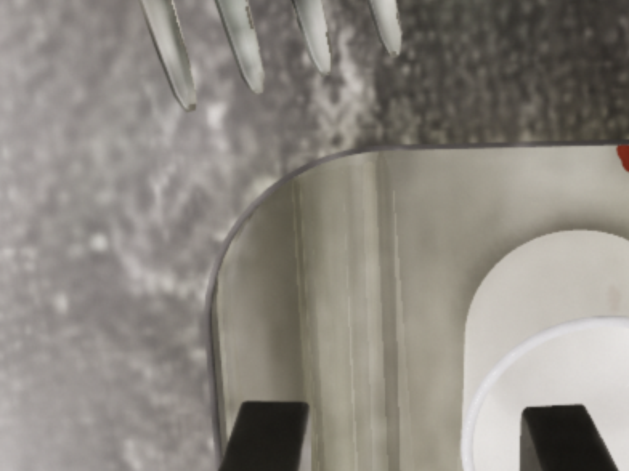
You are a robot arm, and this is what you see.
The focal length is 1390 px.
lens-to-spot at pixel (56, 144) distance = 308 mm
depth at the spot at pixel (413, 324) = 469 mm
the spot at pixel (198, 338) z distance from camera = 321 mm
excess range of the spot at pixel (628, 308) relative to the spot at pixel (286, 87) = 75 mm
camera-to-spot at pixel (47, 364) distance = 326 mm
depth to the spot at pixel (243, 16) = 125 mm
